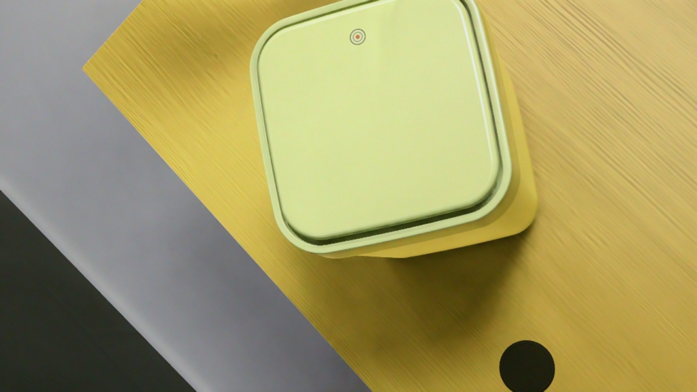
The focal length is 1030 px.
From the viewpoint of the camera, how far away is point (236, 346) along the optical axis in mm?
2005

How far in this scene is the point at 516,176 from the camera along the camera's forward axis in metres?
0.865

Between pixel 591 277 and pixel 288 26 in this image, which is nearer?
pixel 288 26

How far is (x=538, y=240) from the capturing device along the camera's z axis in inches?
43.89

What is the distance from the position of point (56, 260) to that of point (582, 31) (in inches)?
50.81

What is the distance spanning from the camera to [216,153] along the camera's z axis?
1238 mm

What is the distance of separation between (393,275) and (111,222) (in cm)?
109.9

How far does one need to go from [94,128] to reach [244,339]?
55.3 cm

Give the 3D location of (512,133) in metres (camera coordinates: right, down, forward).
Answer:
(0.140, -0.053, 0.879)

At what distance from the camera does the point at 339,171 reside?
88.0 cm

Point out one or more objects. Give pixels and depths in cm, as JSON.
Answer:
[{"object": "yellow-green garbage bin", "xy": [430, 163], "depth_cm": 85.7}]

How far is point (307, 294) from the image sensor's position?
1.185 m

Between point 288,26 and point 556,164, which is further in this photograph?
point 556,164

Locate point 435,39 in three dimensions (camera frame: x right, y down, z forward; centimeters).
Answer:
(7.3, -13.2, 86.8)

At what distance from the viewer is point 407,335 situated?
3.758ft

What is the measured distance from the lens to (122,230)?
210.6 cm

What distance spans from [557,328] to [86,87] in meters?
1.371

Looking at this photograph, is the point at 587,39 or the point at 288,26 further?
the point at 587,39
